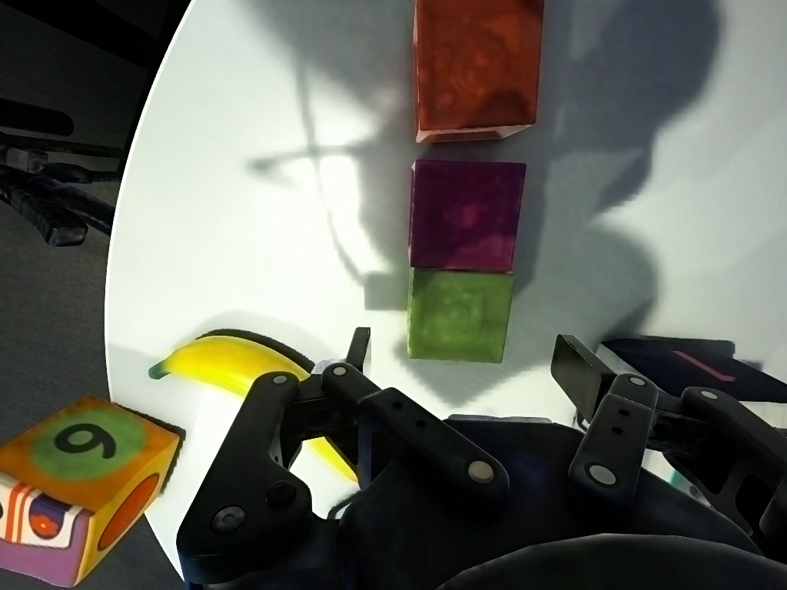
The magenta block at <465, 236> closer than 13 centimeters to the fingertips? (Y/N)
Y
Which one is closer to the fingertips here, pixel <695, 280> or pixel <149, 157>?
pixel <695, 280>
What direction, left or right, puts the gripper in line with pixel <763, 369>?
right
